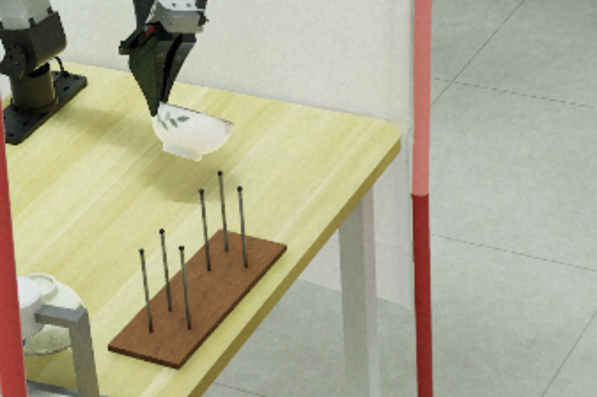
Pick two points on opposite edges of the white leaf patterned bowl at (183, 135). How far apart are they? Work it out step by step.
Actual span: about 9.7 cm
Edges: (152, 123), (222, 143)
Span in the image = sqrt((222 - 152)^2 + (143 - 123)^2) = 73 px
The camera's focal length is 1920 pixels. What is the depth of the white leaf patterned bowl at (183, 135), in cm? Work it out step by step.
Distance from the camera = focal length * actual span / span in the image = 1920 * 9.7 / 73 = 255.1 cm
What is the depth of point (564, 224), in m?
3.833
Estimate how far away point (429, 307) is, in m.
2.865
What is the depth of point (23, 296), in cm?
206.9
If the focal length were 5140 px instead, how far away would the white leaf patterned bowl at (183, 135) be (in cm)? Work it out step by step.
Distance from the camera = focal length * actual span / span in the image = 5140 * 9.7 / 73 = 683.0 cm
